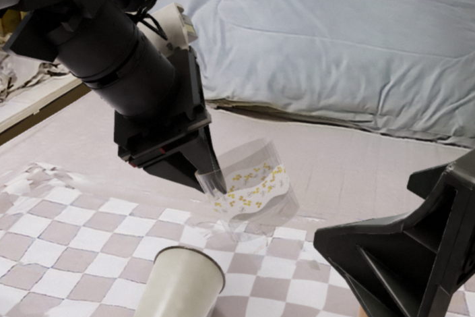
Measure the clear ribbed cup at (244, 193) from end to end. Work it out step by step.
True span ≈ 6.9 cm
Edges: (213, 209), (286, 173)
Span in pixels = √((286 - 213)² + (209 - 173)²) = 81 px
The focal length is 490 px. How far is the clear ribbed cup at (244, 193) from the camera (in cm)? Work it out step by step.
Distance from the camera = focal length × true span / span in pixels = 490 × 6.9 / 81 = 41.7 cm
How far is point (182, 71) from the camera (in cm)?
40.2
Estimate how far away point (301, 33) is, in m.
1.201
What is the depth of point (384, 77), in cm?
116.2
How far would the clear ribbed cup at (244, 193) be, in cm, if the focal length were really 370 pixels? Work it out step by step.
Distance from the camera = focal length × true span / span in pixels = 370 × 6.9 / 81 = 31.5 cm
